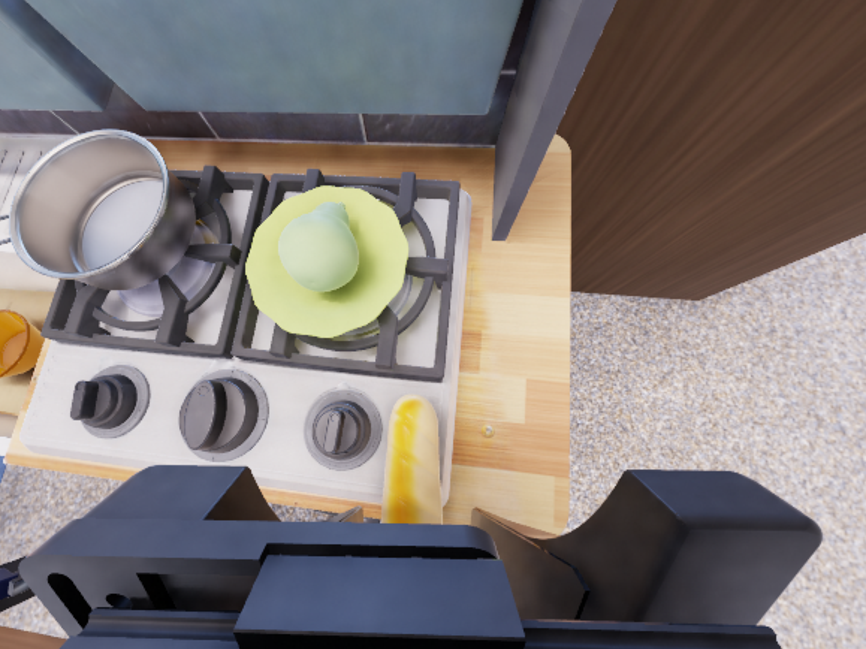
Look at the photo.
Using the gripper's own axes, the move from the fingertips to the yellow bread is 0mm to the right, 33mm up and 16mm forward.
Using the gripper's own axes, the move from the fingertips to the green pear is 55mm to the left, 125mm up and 36mm forward.
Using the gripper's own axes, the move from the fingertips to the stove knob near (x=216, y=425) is 116mm to the left, 32mm up and 28mm forward.
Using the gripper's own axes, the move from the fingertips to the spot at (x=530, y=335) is 77mm to the right, 72mm up and 80mm forward.
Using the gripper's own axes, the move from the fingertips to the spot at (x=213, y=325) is 141mm to the left, 77mm up and 81mm forward.
